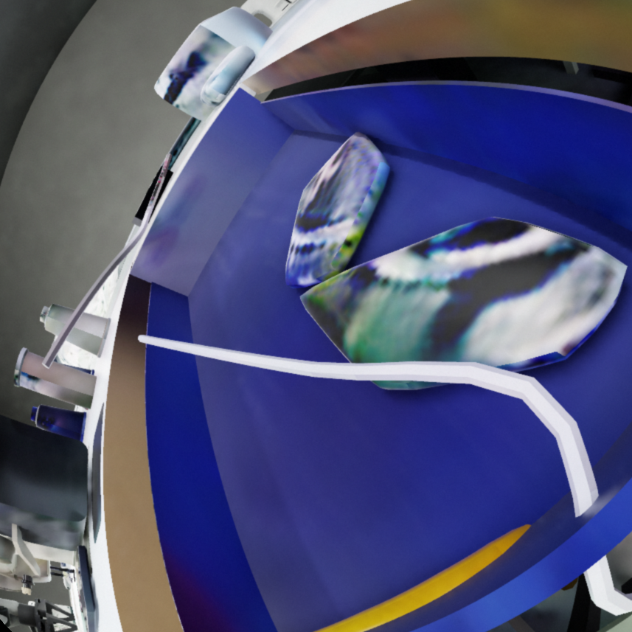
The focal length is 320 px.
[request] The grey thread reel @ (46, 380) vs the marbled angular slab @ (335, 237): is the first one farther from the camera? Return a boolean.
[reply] true
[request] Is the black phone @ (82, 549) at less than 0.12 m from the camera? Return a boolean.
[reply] false
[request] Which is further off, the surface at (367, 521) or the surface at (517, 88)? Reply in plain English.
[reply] Looking at the surface at (367, 521) and the surface at (517, 88), the one further back is the surface at (367, 521).
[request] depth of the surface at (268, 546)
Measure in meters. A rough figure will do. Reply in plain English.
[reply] The camera sees the surface at (268, 546) at a depth of 0.19 m.
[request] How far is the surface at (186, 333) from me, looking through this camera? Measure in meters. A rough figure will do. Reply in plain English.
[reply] The surface at (186, 333) appears at a camera distance of 0.42 m.
